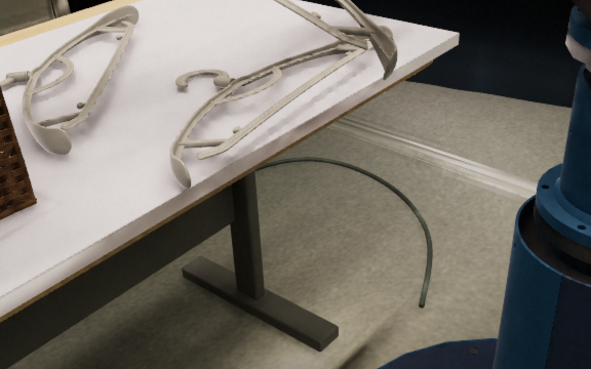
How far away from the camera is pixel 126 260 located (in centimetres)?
122.6

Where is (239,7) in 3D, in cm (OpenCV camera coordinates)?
(-8.7, -27.5, 114.3)

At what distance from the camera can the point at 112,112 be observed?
831 mm

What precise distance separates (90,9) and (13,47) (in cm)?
22.3

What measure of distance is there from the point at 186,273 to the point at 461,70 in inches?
48.03

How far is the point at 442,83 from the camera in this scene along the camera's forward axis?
241.7cm

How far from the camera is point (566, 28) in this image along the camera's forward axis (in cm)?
212.4

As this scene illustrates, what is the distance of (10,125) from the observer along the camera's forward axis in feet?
2.049

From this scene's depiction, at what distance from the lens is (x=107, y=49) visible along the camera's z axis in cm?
100.5

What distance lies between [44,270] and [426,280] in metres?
1.084

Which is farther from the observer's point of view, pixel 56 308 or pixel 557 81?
pixel 557 81

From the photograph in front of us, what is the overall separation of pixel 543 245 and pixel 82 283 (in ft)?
2.563

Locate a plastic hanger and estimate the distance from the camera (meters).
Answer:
(174,153), 0.706 meters

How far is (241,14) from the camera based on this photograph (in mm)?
1112

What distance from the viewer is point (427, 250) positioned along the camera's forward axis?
1.648 meters

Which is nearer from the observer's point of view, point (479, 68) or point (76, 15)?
point (76, 15)

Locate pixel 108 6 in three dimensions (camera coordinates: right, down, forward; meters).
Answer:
(-0.313, -0.297, 1.231)

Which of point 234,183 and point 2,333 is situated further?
point 234,183
